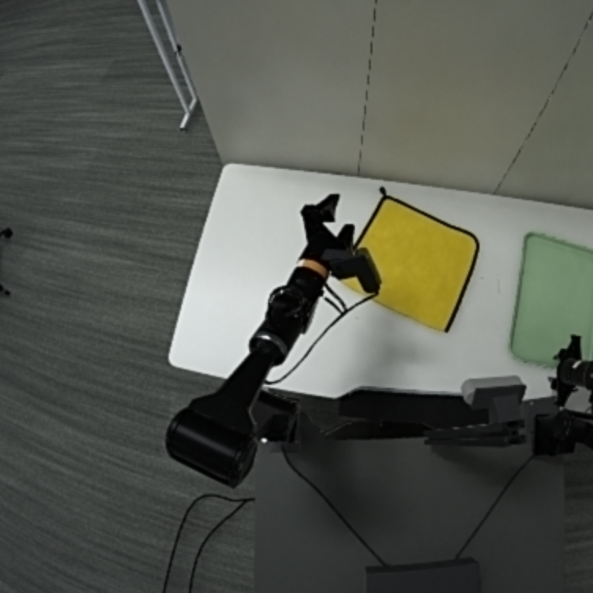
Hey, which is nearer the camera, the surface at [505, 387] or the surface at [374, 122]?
the surface at [505, 387]
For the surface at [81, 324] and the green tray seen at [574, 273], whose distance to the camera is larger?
the surface at [81, 324]
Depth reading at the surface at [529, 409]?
88 centimetres
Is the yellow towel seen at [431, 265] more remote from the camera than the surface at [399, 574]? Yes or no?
yes
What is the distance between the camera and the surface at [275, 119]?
97 centimetres
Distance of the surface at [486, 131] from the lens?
85 centimetres
